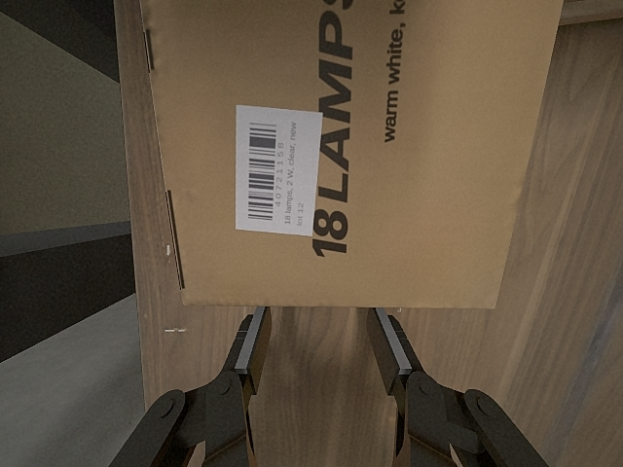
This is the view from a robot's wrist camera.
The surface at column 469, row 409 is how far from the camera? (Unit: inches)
2.5 in
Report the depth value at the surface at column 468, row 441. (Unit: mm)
66 mm
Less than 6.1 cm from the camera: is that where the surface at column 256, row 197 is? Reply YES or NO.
NO
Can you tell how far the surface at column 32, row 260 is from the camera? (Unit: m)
0.257 m
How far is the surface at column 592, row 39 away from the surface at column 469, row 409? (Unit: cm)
27.7 cm
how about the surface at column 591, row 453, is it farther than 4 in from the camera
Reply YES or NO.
YES
